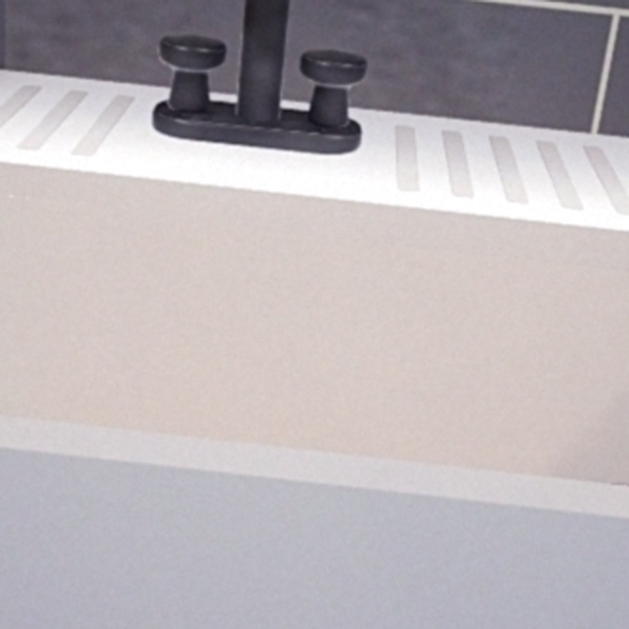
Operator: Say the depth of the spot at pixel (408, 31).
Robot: 20.6 inches
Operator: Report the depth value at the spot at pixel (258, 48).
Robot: 18.1 inches
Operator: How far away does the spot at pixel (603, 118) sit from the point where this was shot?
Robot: 21.0 inches
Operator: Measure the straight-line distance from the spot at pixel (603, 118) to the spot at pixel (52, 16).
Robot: 8.7 inches
